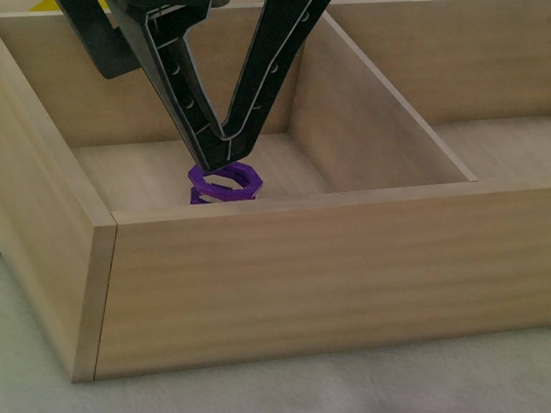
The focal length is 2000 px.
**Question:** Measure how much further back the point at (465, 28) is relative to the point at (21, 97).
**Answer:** approximately 112 millimetres

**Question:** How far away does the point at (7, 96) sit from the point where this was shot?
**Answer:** approximately 557 millimetres

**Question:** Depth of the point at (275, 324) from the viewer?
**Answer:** approximately 545 millimetres

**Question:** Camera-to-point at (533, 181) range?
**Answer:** approximately 560 millimetres

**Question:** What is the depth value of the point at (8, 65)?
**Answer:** approximately 565 millimetres

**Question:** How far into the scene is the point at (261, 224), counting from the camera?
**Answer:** approximately 523 millimetres

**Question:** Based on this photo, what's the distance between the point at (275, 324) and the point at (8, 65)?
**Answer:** approximately 106 millimetres

